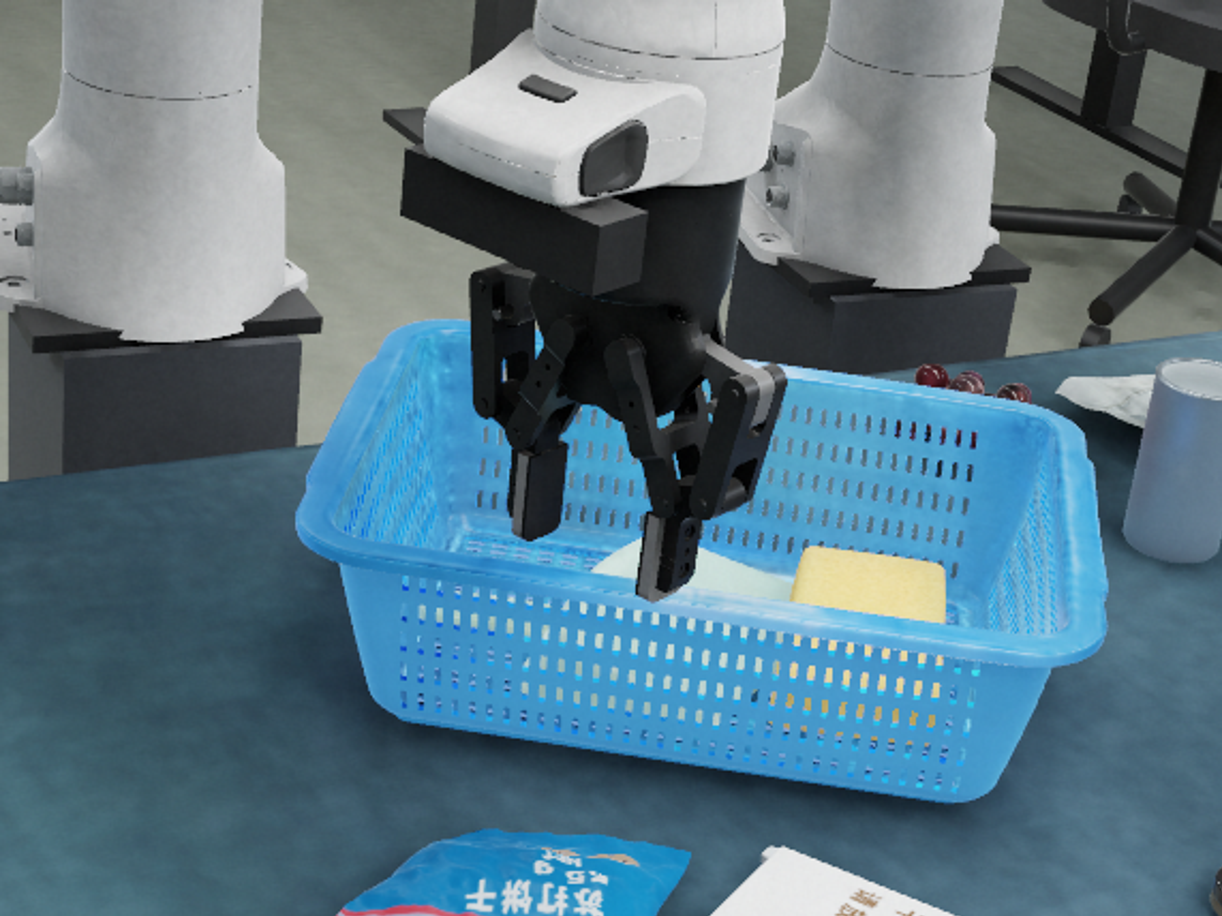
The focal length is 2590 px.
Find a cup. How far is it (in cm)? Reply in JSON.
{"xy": [1214, 394], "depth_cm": 139.5}
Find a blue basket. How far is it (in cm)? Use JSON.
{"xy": [426, 484], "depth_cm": 128.8}
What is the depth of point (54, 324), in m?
1.475
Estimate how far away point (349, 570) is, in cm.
109.9
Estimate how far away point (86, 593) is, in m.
1.224
